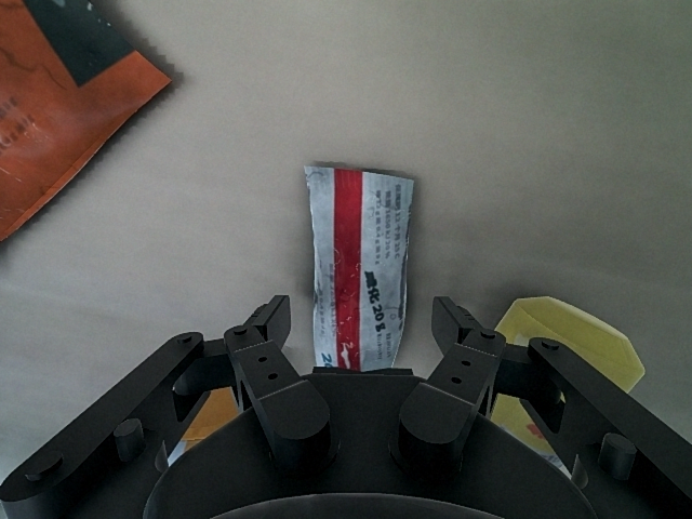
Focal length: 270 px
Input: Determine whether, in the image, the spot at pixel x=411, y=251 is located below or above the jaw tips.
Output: Above
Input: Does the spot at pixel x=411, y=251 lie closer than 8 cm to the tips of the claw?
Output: Yes
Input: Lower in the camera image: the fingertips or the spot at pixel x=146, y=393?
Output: The spot at pixel x=146, y=393
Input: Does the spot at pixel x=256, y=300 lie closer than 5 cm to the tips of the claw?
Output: No
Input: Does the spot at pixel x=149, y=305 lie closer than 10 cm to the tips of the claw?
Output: No
